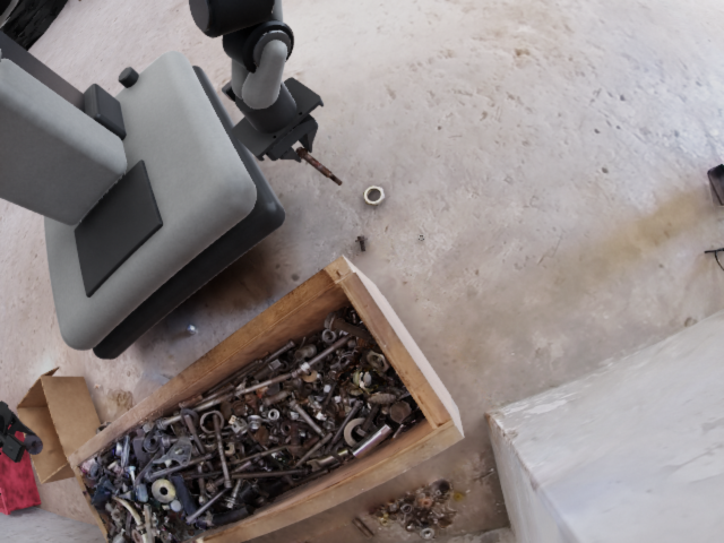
depth from camera for the long grey rod near <338, 344>
(in cm)
It's about 48.7 cm away.
How far away does the shiny metal sleeve near <356, 450> sit from the point where this was shot, in cm?
Its depth is about 43.7 cm.
Report the depth value at pixel <251, 42>. (in cm)
26.8 cm, roughly.
Distance of the shiny metal sleeve near <356, 450> relative to pixel <342, 462>, in cm?
About 3.2 cm, straight-line.
Which has the lower depth value, pixel <558, 183> or pixel <342, 462>?
Pixel <342, 462> is nearer.
Need depth of pixel <472, 405> from the camera. (in cm)
I'd say 51.7 cm.
How far into the scene is pixel <566, 507>, counting from the camera, in cm?
About 15.5 cm from the camera.
If I'm looking through this camera, how far away is pixel <482, 447>, in cm?
I'd say 49.7 cm.
